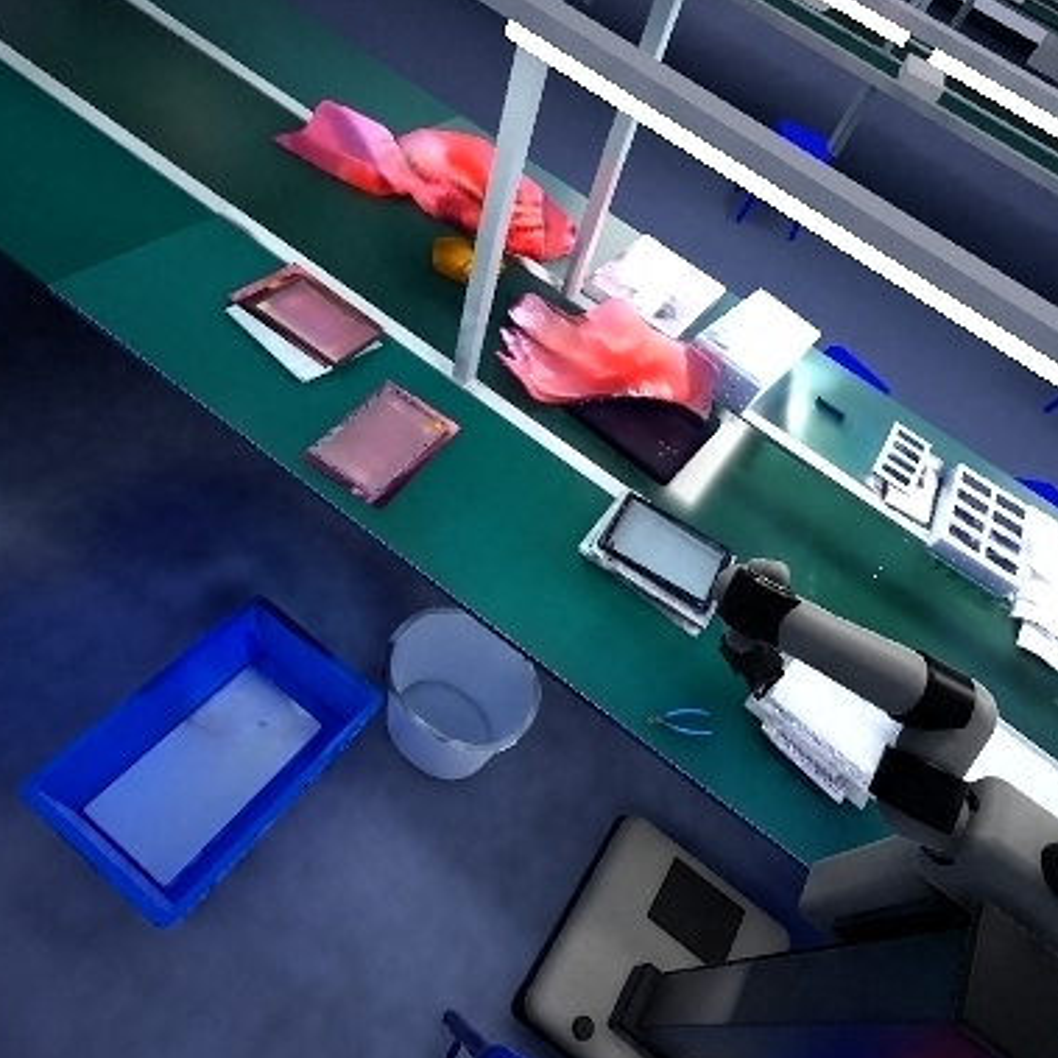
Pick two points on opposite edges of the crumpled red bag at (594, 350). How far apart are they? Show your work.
Physical span ≈ 52.1 cm
Opposite edges: (505, 340), (714, 364)
Span in pixels = √((714 − 505)² + (364 − 340)²) = 210 px
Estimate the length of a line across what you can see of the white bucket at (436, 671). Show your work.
Physical span ≈ 36.2 cm
Opposite edges: (392, 633), (506, 747)
Span in pixels = √((506 − 392)² + (747 − 633)²) = 161 px
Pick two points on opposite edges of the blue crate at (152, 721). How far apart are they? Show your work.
Physical span ≈ 41.2 cm
Opposite edges: (141, 687), (274, 820)
Span in pixels = √((274 − 141)² + (820 − 687)²) = 188 px
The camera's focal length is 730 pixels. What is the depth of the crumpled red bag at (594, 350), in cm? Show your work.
Depth = focal length × physical span / span in pixels = 730 × 52.1 / 210 = 181.1 cm
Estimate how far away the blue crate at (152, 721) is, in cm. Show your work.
Depth = focal length × physical span / span in pixels = 730 × 41.2 / 188 = 160.0 cm
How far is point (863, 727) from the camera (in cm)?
136.9
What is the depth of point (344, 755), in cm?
182.4
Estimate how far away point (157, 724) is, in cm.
167.1
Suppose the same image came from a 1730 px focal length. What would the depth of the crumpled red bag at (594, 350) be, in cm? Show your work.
Depth = focal length × physical span / span in pixels = 1730 × 52.1 / 210 = 429.2 cm
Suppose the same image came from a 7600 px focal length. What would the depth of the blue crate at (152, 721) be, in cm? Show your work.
Depth = focal length × physical span / span in pixels = 7600 × 41.2 / 188 = 1665.5 cm
